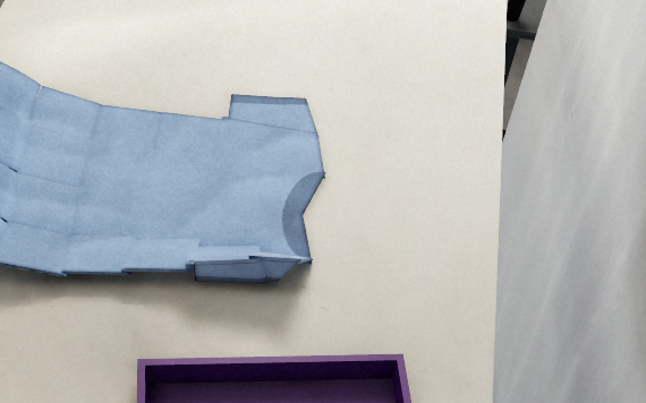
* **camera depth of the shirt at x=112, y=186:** 1.36 m
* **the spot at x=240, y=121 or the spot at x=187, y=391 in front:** The spot at x=187, y=391
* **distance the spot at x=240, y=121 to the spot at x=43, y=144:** 0.25 m
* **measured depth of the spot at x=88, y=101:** 1.45 m
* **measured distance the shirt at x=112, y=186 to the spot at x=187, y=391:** 0.30 m
